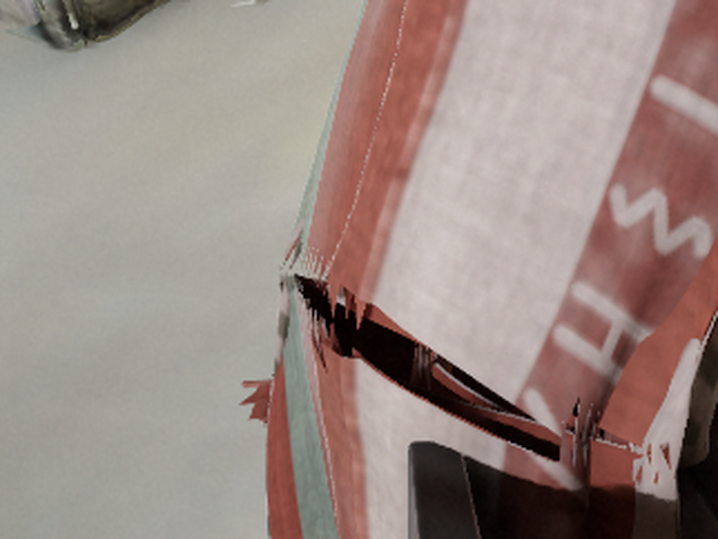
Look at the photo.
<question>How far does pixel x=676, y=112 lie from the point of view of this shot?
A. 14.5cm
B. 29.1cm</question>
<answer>A</answer>
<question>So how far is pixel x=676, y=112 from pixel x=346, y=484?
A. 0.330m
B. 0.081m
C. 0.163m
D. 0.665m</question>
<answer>B</answer>
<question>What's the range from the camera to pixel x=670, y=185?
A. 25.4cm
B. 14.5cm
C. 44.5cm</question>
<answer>B</answer>
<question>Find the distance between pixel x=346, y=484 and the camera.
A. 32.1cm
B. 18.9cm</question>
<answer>B</answer>
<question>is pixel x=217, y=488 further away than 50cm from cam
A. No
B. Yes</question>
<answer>B</answer>
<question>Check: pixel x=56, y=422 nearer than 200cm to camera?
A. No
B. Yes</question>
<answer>B</answer>
